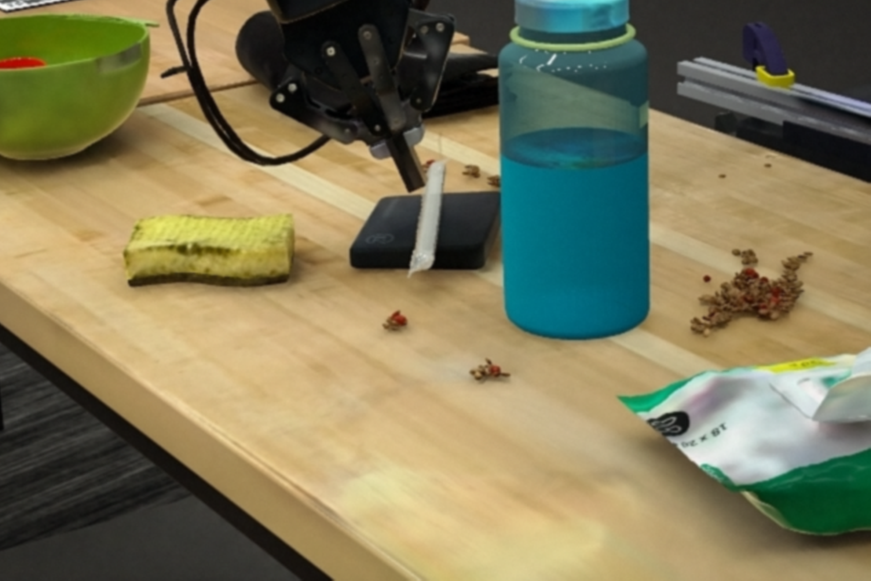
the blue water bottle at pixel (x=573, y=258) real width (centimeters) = 9
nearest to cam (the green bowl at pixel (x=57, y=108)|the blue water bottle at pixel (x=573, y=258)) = blue water bottle
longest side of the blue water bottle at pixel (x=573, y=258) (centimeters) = 19
